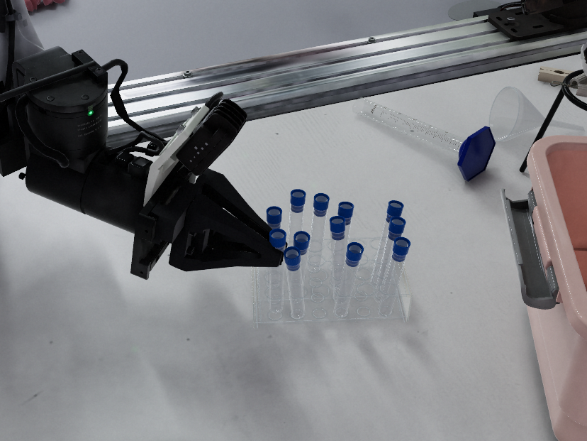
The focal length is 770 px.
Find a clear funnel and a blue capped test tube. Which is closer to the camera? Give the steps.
Clear funnel: at (506, 105), depth ≈ 86.5 cm
Blue capped test tube: at (393, 282), depth ≈ 61.8 cm
Comparison: 61.8 < 86.5
Answer: blue capped test tube
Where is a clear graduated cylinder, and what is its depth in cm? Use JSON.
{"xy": [474, 156], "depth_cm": 78.8}
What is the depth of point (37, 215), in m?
0.75
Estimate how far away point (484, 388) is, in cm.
59.8
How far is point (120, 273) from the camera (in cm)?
69.0
